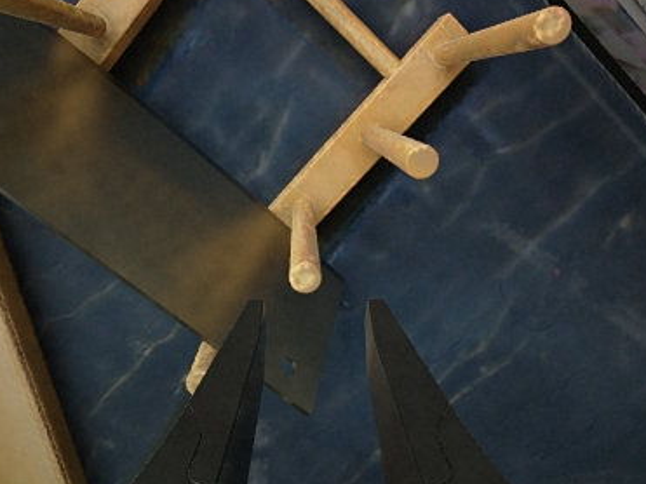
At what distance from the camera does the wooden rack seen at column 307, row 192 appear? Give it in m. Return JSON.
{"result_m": 0.22}

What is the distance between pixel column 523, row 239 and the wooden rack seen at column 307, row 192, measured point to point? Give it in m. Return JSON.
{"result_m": 0.11}

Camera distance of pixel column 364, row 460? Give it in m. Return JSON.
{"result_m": 0.28}

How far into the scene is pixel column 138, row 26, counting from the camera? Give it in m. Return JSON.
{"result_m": 0.20}

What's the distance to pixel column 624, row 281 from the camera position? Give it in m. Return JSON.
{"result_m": 0.26}

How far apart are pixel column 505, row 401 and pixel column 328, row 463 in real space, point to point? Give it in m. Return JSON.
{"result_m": 0.10}

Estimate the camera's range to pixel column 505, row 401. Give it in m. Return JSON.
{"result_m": 0.27}

